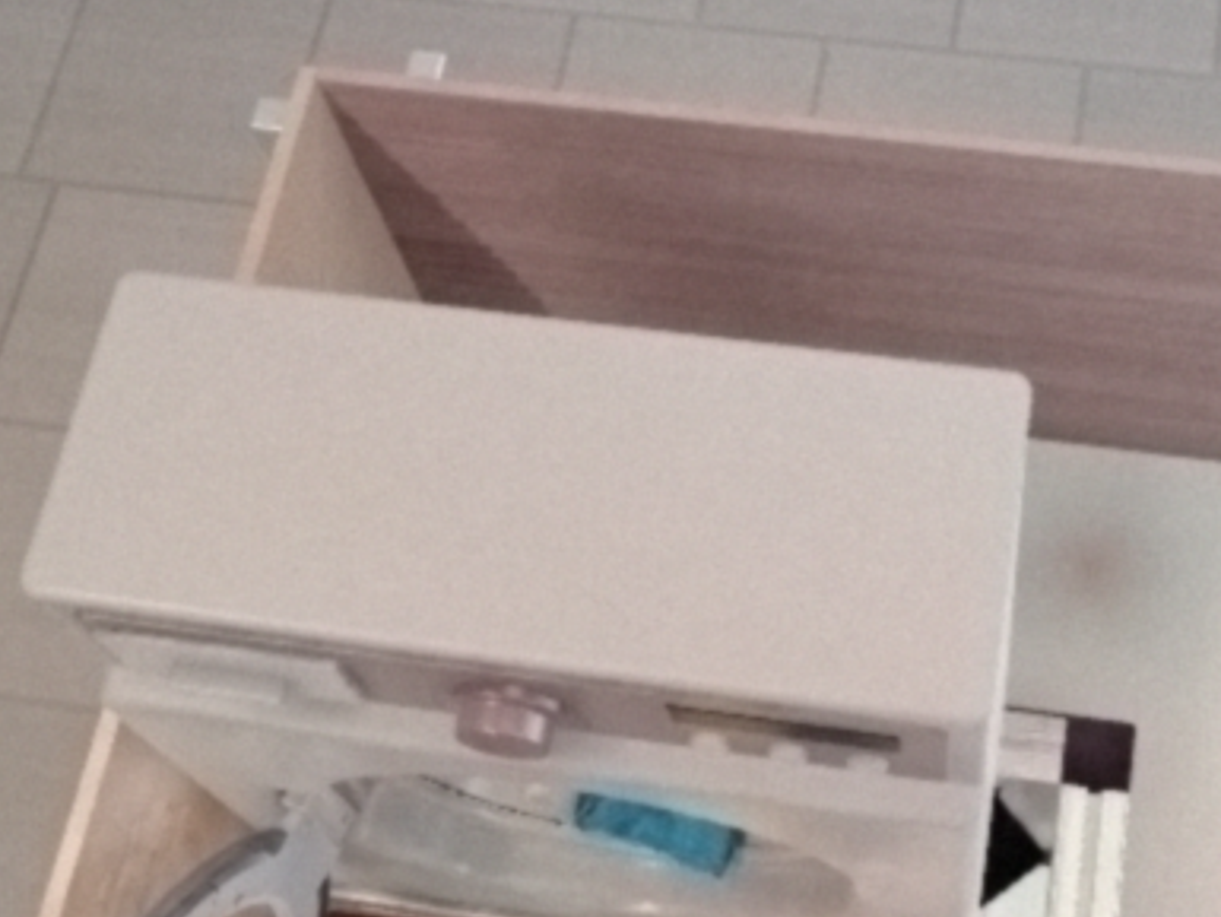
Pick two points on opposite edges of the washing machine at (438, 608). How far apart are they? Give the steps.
Actual size ≈ 38.2 cm
Opposite edges: (25, 561), (1004, 674)
Apparent size = √((1004 - 25)² + (674 - 561)²) = 985 px
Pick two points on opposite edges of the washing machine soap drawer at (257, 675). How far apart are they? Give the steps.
Actual size ≈ 10.4 cm
Opposite edges: (117, 656), (364, 691)
Apparent size = √((364 - 117)² + (691 - 656)²) = 249 px
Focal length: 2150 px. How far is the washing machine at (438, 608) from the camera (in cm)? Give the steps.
Depth = focal length · actual size / apparent size = 2150 · 38.2 / 985 = 83.4 cm
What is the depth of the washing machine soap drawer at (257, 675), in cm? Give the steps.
Depth = focal length · actual size / apparent size = 2150 · 10.4 / 249 = 89.8 cm
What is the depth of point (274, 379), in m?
0.87
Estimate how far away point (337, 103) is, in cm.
118.9
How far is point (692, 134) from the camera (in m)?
1.16
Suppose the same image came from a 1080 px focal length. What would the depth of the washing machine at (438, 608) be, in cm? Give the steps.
Depth = focal length · actual size / apparent size = 1080 · 38.2 / 985 = 41.9 cm
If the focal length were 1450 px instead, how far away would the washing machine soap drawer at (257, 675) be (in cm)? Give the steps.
Depth = focal length · actual size / apparent size = 1450 · 10.4 / 249 = 60.6 cm
